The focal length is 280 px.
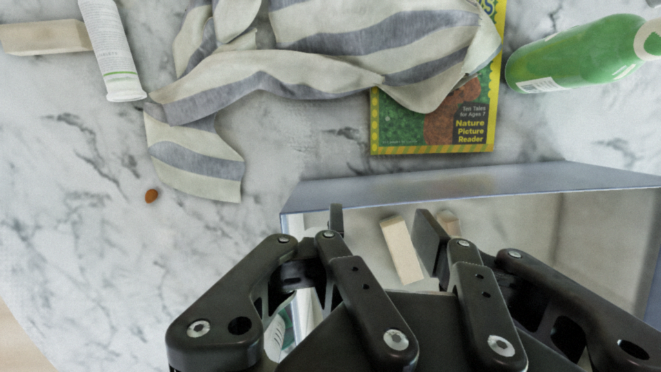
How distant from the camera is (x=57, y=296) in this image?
13.82 inches

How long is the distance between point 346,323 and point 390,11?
9.85 inches

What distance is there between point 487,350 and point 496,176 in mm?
233

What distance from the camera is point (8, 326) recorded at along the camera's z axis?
1223 mm

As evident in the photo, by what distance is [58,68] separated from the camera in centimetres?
28.8

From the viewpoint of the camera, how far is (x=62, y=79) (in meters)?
0.290

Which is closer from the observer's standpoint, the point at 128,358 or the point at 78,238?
the point at 78,238

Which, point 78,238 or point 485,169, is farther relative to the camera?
point 78,238

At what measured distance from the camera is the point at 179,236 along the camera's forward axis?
33.4 cm

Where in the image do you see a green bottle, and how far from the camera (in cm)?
(611, 53), 19.1 cm

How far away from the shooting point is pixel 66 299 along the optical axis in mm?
352

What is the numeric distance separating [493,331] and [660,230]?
0.918 ft

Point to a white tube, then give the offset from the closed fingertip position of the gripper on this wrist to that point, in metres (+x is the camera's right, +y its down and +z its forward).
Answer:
(115,42), offset (-0.226, -0.152, 0.092)

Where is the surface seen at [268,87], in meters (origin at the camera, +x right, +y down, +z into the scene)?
(-0.059, -0.094, 0.268)

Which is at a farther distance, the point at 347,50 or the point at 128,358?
the point at 128,358

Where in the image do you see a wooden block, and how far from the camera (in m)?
(412, 272), 0.314 m

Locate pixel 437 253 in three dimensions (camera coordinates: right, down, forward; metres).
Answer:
(0.049, 0.031, 0.130)

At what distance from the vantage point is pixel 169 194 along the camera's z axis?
321 millimetres

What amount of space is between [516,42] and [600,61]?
108 millimetres

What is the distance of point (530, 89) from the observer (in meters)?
0.271

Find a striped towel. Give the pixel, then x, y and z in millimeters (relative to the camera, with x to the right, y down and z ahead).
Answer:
(417, 61), at (81, -115, 261)
